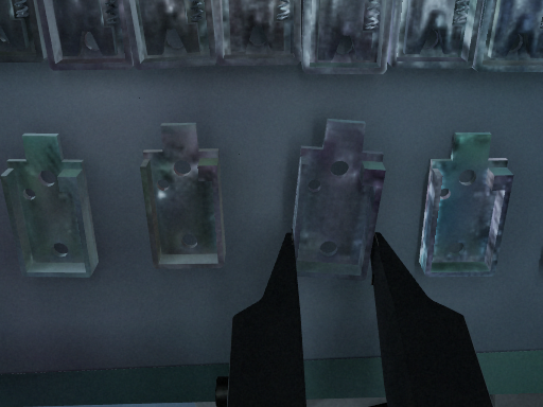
The finished housing at pixel (65, 16) and the translucent housing at pixel (489, 189) are 0.108 meters apart.
Comparing how far the translucent housing at pixel (489, 189) and the finished housing at pixel (65, 16) are from the camera, the farther is the translucent housing.
Straight-line distance, the spot at pixel (493, 175) to the spot at pixel (249, 374): 0.080 meters.
The range from the camera to the spot at pixel (351, 293) is 0.161 meters.
As the crow flies, the spot at pixel (81, 136) to the spot at pixel (15, 188) is 0.021 meters.
From the spot at pixel (351, 293) to the spot at pixel (468, 154) it is 0.050 meters.
The estimated depth of the spot at pixel (468, 154) from the camera is 0.139 meters.
